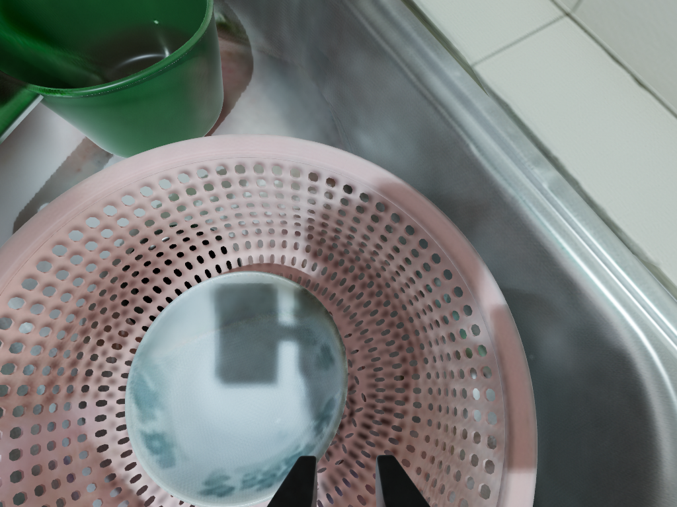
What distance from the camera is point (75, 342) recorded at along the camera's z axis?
0.239 meters

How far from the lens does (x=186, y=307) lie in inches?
9.93

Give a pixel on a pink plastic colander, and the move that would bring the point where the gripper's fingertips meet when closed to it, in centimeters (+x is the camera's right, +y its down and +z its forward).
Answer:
(499, 328), offset (7.8, -1.5, 9.9)

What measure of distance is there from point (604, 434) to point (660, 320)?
67mm

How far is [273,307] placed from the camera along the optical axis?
0.889ft

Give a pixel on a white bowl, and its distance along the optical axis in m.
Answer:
(227, 414), 0.258 m

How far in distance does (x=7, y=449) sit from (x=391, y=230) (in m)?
0.266

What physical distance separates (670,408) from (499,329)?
7.6 centimetres

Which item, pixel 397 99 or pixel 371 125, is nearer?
pixel 397 99

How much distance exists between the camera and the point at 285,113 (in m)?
0.350

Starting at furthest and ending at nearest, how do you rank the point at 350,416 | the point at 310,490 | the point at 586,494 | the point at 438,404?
the point at 350,416, the point at 438,404, the point at 586,494, the point at 310,490

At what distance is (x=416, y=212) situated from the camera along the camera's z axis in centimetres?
20.8

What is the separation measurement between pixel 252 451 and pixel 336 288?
0.123 meters

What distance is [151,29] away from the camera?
340 millimetres

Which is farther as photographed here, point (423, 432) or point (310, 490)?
point (423, 432)

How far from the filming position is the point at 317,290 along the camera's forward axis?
11.59 inches

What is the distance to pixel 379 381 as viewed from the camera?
276 mm

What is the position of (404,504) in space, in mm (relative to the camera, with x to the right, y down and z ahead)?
(12, 48, 73)

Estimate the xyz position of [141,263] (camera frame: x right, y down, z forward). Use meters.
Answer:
(-0.133, 0.007, 0.262)
